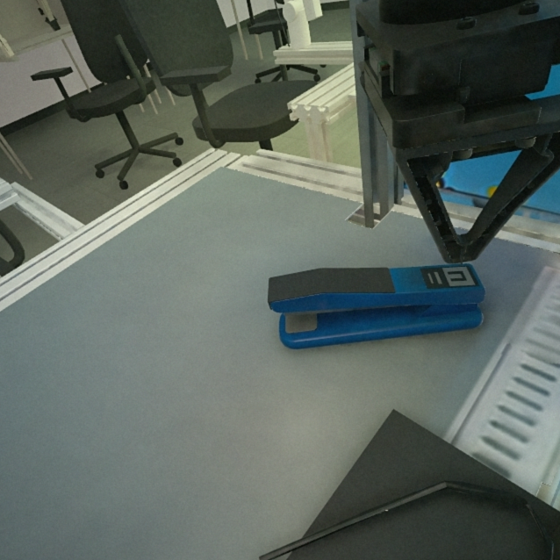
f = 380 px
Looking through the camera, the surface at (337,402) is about 23.7 centimetres away.
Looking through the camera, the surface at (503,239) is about 31.8 centimetres away.
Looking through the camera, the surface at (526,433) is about 20.2 centimetres away.
